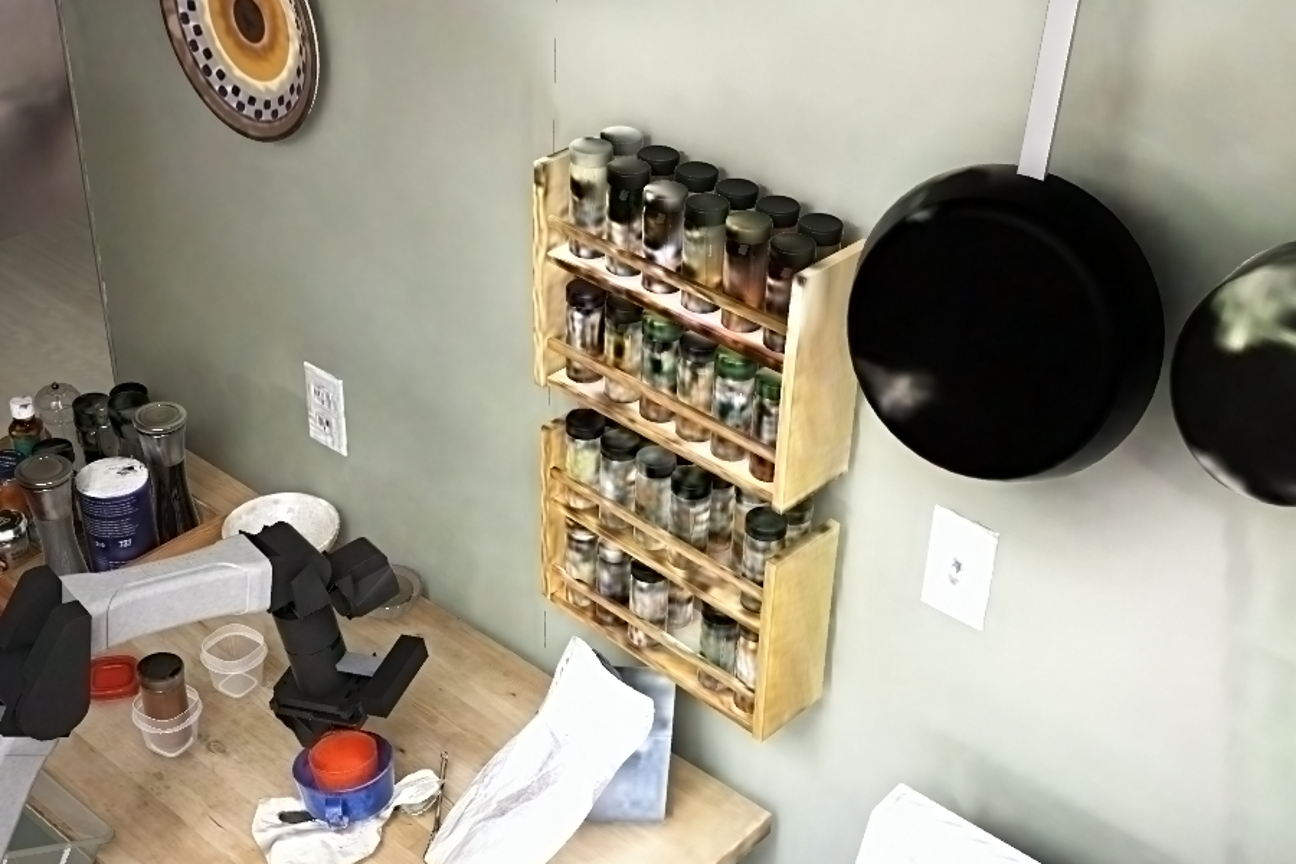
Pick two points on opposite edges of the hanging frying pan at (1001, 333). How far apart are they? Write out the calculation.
Physical span ≈ 21.4 cm
Opposite edges: (849, 294), (1119, 221)
Apparent span = sqrt((1119 - 849)^2 + (294 - 221)^2) = 280 px
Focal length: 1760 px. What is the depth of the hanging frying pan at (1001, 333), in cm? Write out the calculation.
Depth = focal length * physical span / apparent span = 1760 * 21.4 / 280 = 134.5 cm
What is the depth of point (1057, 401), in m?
1.31
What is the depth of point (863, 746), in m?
1.84
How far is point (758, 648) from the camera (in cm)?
170.3
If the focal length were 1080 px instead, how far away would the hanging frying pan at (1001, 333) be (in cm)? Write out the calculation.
Depth = focal length * physical span / apparent span = 1080 * 21.4 / 280 = 82.5 cm
